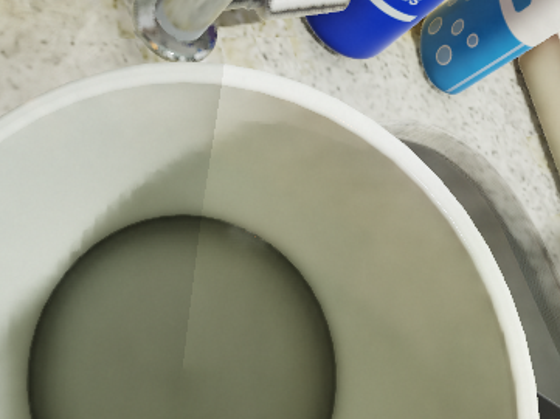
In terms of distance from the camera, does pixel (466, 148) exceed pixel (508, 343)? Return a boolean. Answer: true
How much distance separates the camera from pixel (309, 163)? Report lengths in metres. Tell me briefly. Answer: Close to 0.102 metres.
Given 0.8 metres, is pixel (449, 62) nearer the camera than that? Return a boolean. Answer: true
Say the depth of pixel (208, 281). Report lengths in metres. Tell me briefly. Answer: 0.165 metres.
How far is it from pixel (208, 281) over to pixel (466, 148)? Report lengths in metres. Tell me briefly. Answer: I get 0.304 metres.
